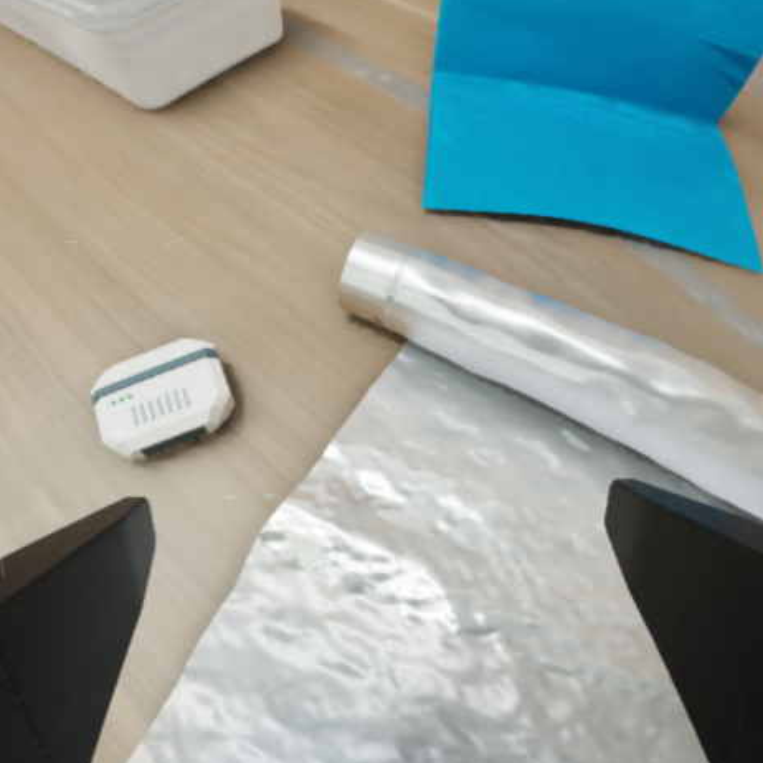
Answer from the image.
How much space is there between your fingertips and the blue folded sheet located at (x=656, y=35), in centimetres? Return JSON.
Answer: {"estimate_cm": 38.5}
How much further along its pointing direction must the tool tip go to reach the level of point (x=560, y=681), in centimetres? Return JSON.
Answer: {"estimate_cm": 5.9}
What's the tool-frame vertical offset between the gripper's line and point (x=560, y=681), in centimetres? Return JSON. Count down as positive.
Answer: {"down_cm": 10.4}
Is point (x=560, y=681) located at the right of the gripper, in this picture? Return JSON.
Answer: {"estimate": true}
